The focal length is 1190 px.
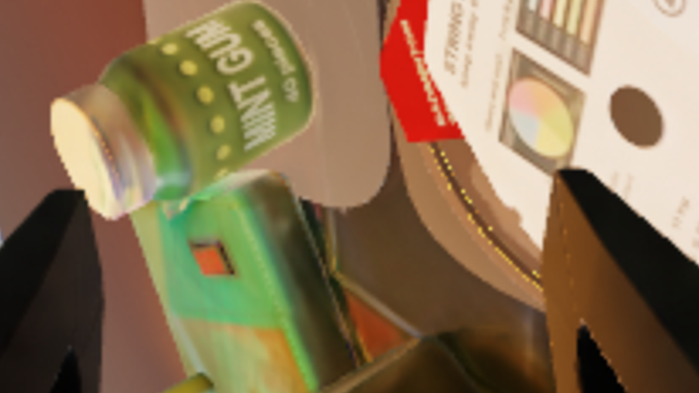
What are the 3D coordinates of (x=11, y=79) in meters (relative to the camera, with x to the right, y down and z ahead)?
(-0.174, -0.060, 0.609)

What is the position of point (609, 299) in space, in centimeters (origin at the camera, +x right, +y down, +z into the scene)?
(2.0, 0.8, 9.4)

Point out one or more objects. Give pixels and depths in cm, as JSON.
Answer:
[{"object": "gum jar", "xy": [157, 130], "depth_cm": 34.4}]

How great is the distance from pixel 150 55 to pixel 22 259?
0.866 feet

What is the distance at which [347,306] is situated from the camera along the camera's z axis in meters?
0.429

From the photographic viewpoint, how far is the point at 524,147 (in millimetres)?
295

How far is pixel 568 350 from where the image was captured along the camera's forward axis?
0.109m

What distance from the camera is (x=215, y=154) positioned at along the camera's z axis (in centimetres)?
35.4

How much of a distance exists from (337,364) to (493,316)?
8.5 centimetres

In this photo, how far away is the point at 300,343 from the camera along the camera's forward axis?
0.417 meters

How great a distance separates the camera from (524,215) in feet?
1.009

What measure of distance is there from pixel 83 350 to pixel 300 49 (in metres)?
0.267

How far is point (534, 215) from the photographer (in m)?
0.304

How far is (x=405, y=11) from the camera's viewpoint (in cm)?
31.1
